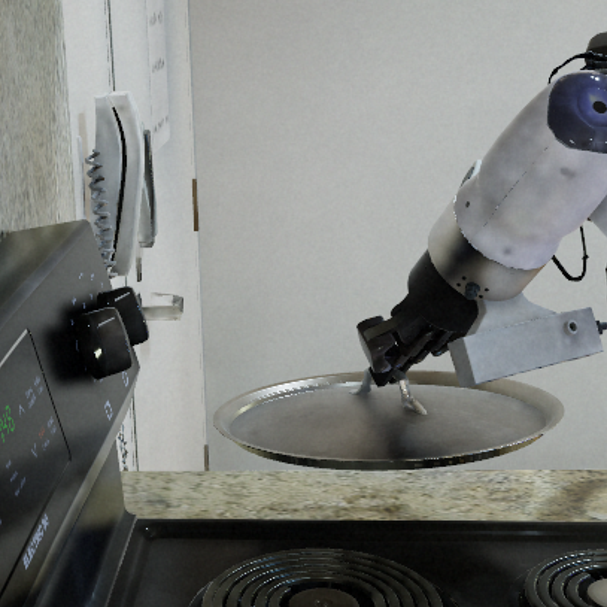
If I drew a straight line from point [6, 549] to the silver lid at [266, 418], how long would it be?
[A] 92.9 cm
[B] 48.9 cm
B
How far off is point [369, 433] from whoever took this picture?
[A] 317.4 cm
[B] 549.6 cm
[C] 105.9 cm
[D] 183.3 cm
C
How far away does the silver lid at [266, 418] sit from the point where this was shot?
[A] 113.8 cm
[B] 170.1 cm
A
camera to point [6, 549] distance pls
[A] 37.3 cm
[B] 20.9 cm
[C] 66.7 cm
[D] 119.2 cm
C
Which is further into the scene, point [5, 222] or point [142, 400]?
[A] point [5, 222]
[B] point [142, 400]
B
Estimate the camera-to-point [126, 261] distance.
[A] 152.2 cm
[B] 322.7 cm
A
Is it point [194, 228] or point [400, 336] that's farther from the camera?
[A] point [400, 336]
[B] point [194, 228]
B
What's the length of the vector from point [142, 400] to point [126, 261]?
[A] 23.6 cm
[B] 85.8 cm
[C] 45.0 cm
C
